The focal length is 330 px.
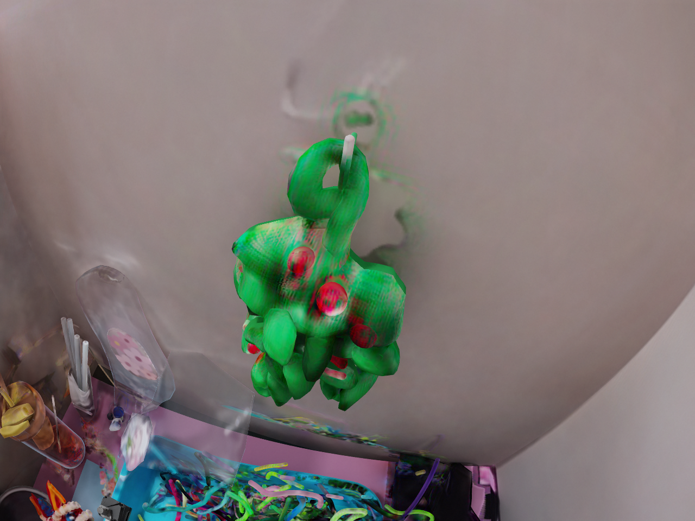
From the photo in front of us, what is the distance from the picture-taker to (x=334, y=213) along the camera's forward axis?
119 millimetres

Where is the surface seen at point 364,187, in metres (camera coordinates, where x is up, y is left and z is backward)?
(0.027, -0.006, -0.117)

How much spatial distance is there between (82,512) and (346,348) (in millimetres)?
464

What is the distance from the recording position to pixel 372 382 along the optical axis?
16.4cm

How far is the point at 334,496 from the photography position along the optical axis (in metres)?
0.328

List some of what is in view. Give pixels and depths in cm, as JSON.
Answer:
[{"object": "green hanging ornament", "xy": [303, 254], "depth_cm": 11.7}, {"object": "clear plastic bag", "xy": [203, 436], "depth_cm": 31.4}]

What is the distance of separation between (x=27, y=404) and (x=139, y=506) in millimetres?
223

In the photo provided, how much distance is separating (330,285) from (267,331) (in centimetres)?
3.0

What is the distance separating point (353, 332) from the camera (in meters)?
0.119

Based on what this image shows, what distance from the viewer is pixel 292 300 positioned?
11.9 centimetres

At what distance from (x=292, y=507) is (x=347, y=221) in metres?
0.383

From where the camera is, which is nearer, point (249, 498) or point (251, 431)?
point (249, 498)

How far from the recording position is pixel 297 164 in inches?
4.56

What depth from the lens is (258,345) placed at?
0.481ft

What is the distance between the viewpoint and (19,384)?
27.1cm

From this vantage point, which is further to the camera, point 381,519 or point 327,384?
point 381,519

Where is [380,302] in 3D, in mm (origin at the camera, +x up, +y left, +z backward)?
(-16, -13, -122)

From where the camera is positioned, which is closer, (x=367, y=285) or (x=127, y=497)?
(x=367, y=285)
